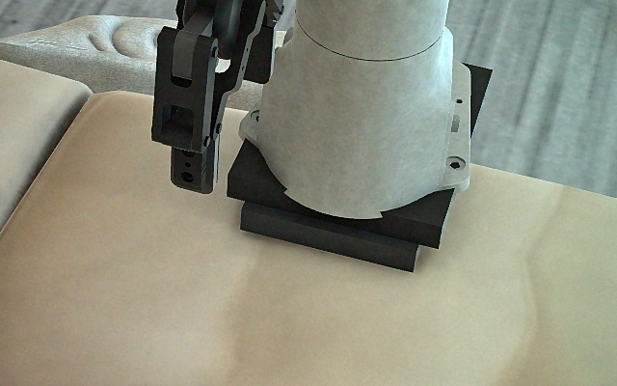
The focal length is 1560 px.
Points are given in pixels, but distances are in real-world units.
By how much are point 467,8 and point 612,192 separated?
0.39 metres

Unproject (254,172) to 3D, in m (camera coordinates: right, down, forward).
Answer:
(-0.041, -0.016, 1.209)

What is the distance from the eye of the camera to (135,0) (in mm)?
2106

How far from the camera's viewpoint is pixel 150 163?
129.6 cm

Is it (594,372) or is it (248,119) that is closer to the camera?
(594,372)

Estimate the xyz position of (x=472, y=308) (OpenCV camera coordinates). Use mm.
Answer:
(124, 87, 1182)

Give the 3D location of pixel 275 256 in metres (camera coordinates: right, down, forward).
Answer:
(-0.026, 0.049, 1.213)

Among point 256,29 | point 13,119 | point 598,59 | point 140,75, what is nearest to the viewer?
point 256,29

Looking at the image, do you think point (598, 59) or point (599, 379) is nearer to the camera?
point (599, 379)

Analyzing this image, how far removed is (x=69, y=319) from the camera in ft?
3.83

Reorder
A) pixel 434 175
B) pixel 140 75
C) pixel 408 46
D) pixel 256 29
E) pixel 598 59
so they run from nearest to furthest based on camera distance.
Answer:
1. pixel 256 29
2. pixel 408 46
3. pixel 434 175
4. pixel 140 75
5. pixel 598 59

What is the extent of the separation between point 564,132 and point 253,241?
0.83 meters

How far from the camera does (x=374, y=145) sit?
1.15 m

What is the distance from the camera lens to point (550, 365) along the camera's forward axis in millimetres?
1148

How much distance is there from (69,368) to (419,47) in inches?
13.42

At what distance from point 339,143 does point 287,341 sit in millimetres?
152

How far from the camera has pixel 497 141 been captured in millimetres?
1945

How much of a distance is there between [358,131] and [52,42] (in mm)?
443

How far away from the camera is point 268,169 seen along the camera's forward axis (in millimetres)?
1213

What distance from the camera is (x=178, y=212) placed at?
49.21 inches

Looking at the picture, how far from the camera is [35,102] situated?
1.35 metres

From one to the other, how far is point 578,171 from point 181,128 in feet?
4.15

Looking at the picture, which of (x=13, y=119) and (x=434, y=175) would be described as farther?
(x=13, y=119)
